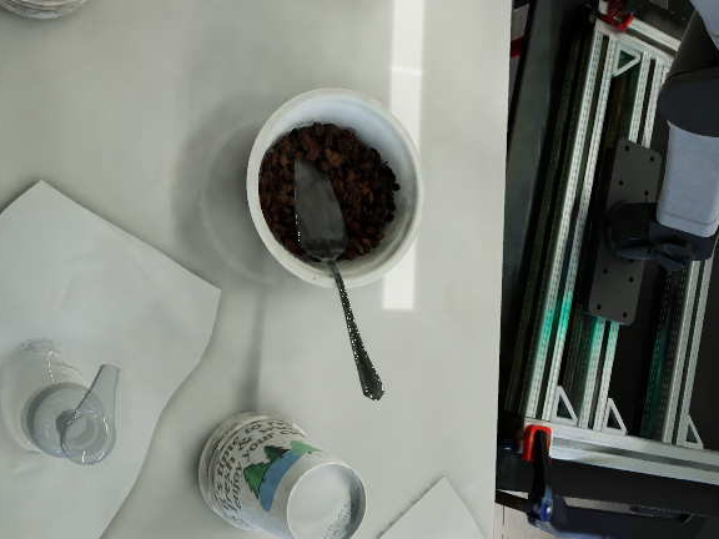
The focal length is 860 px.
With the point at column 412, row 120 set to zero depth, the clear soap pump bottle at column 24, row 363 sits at -19.5 centimeters.
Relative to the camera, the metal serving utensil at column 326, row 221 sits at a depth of 69.1 centimeters.
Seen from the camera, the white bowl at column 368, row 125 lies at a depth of 70.0 centimeters.
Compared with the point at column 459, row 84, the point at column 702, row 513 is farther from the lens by 29.3 centimeters.
